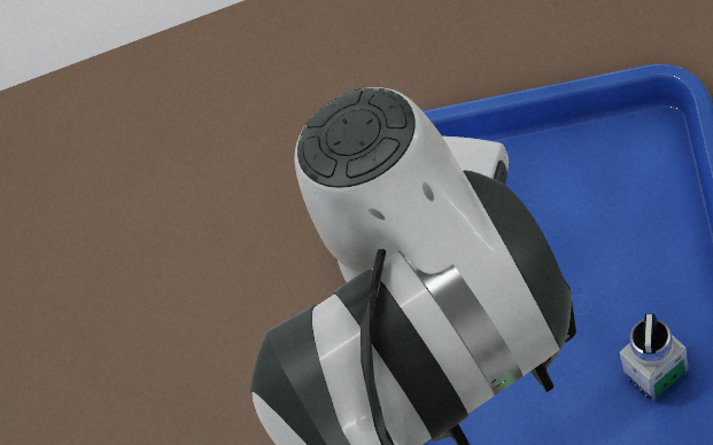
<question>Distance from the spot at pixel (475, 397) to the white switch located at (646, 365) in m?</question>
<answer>0.54 m</answer>
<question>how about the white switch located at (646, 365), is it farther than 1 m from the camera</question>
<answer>yes</answer>
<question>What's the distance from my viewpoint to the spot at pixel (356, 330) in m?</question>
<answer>2.13 m</answer>
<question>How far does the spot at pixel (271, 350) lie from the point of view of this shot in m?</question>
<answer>2.15 m</answer>
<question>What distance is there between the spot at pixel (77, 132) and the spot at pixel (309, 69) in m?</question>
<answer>0.18 m</answer>
